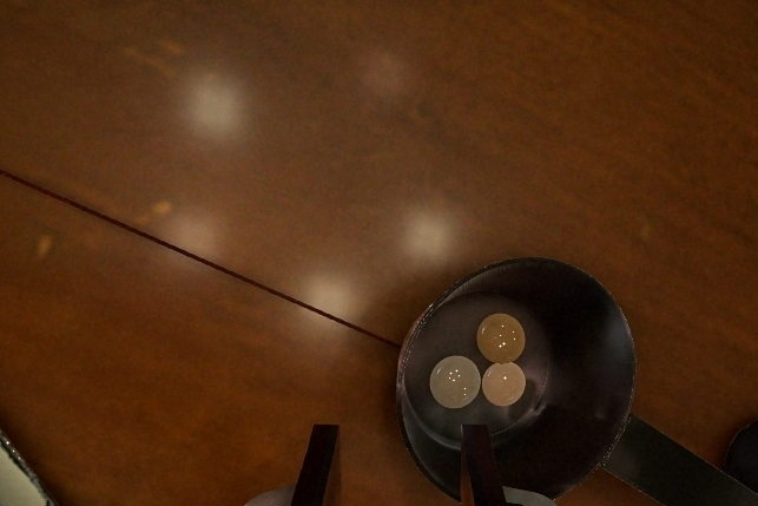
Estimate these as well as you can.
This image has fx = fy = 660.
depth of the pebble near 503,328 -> Roughly 25.5 cm.
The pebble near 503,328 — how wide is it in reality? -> Around 1.9 cm, I'd say.
